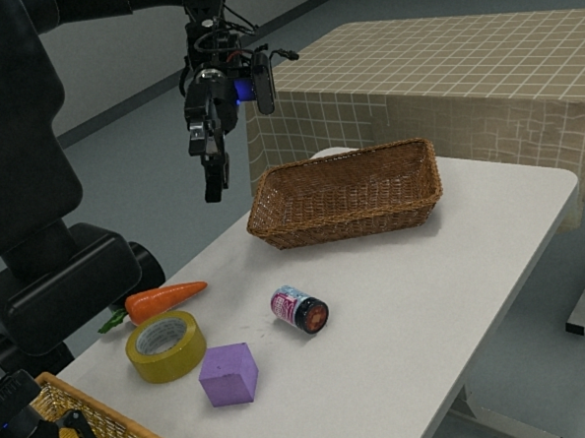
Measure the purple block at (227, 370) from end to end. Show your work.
Physical size ≈ 8.0 cm
Edges: (224, 345), (232, 404)
Size in pixels = √((232 − 224)² + (404 − 345)²) = 60 px
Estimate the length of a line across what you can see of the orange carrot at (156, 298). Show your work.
Physical size ≈ 16.5 cm
Edges: (99, 328), (188, 282)
Size in pixels = √((188 − 99)² + (328 − 282)²) = 100 px
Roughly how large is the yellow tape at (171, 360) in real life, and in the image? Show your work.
Physical size ≈ 10.7 cm
Edges: (133, 364), (200, 330)
Size in pixels = √((200 − 133)² + (364 − 330)²) = 75 px
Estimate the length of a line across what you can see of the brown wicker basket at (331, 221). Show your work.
Physical size ≈ 34.9 cm
Edges: (249, 215), (439, 177)
Size in pixels = √((439 − 249)² + (215 − 177)²) = 194 px
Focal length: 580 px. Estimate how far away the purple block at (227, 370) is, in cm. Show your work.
Depth = focal length × physical size ÷ size in pixels = 580 × 8.0 ÷ 60 = 77.3 cm
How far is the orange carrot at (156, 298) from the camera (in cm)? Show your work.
Depth = focal length × physical size ÷ size in pixels = 580 × 16.5 ÷ 100 = 95.7 cm
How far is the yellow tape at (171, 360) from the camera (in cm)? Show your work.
Depth = focal length × physical size ÷ size in pixels = 580 × 10.7 ÷ 75 = 82.7 cm
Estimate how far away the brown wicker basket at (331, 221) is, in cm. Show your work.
Depth = focal length × physical size ÷ size in pixels = 580 × 34.9 ÷ 194 = 104.3 cm
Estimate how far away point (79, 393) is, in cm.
77.6
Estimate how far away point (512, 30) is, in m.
1.692
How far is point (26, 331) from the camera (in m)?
1.009
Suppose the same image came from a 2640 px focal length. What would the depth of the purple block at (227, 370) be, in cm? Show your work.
Depth = focal length × physical size ÷ size in pixels = 2640 × 8.0 ÷ 60 = 352.0 cm
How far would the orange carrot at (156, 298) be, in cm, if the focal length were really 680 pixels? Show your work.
Depth = focal length × physical size ÷ size in pixels = 680 × 16.5 ÷ 100 = 112.2 cm
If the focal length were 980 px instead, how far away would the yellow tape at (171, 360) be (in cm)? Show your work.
Depth = focal length × physical size ÷ size in pixels = 980 × 10.7 ÷ 75 = 139.8 cm
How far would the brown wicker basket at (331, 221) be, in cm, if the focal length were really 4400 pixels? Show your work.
Depth = focal length × physical size ÷ size in pixels = 4400 × 34.9 ÷ 194 = 791.5 cm
